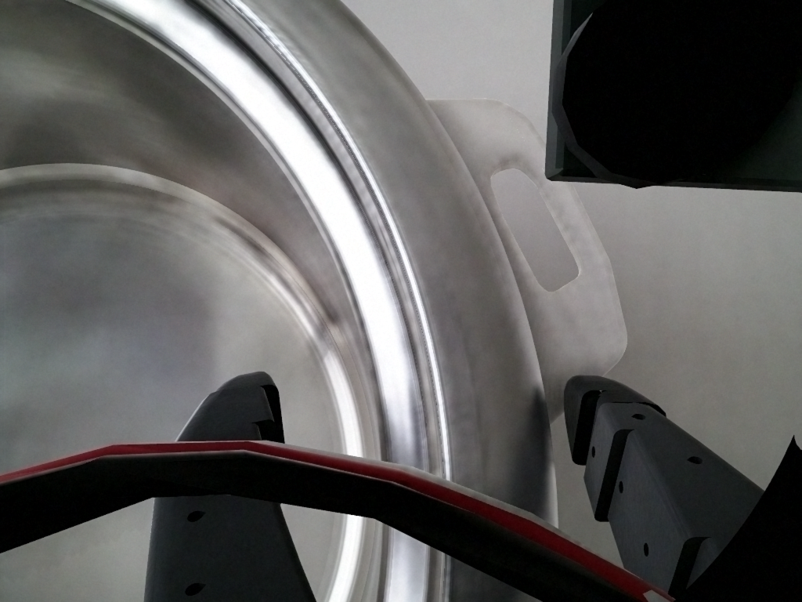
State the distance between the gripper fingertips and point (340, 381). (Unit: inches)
3.4
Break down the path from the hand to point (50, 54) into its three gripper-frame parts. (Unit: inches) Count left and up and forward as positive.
(3.2, 1.5, 2.5)
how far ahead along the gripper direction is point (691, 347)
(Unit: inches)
5.7
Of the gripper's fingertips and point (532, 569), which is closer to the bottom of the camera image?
point (532, 569)
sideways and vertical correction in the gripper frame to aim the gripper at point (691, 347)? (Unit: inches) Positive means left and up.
(-3.8, -3.1)
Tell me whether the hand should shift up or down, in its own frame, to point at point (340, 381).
down
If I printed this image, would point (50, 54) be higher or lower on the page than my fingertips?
higher
